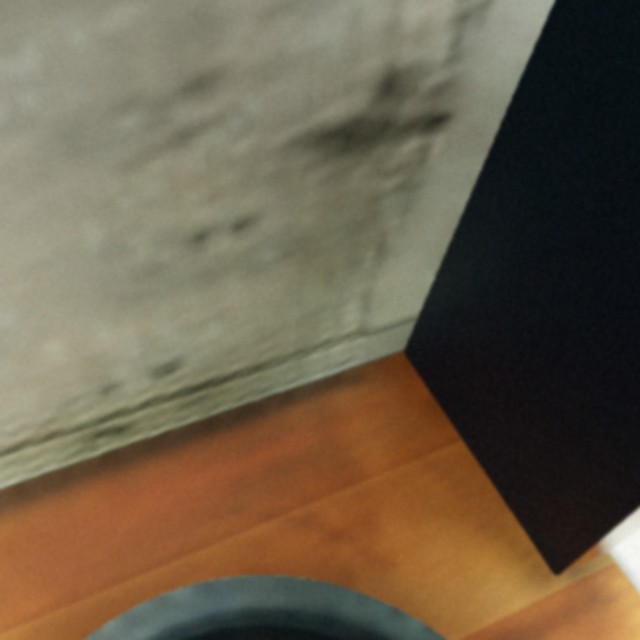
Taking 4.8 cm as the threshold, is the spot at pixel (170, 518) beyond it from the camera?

Yep.

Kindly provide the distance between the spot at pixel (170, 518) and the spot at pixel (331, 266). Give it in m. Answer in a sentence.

Measured in 3D, the distance from the spot at pixel (170, 518) to the spot at pixel (331, 266) is 0.053 m.

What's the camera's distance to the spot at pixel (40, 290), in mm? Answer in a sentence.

In this image, the depth of the spot at pixel (40, 290) is roughly 79 mm.

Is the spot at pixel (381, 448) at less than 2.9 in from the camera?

Nope.

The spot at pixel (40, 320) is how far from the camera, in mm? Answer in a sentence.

In this image, the depth of the spot at pixel (40, 320) is roughly 83 mm.

